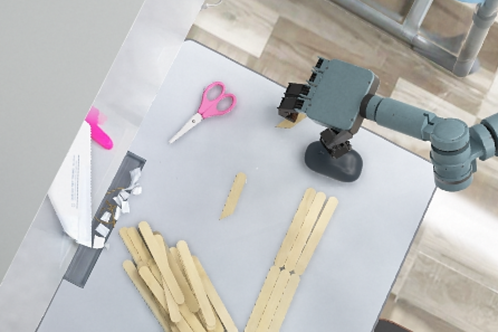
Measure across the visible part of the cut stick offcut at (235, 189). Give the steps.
Physical span ≈ 8.0 cm
Edge pixels: (226, 216), (242, 173)
Span in the image = √((242 − 226)² + (216 − 173)²) = 46 px
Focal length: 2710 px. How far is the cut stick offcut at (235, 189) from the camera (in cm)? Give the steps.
Depth = focal length × physical span / span in the image = 2710 × 8.0 / 46 = 471.3 cm
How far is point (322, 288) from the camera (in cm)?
447.5
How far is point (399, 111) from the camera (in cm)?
432.4
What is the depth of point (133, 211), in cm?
442.4
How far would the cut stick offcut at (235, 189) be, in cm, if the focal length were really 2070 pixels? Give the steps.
Depth = focal length × physical span / span in the image = 2070 × 8.0 / 46 = 360.0 cm
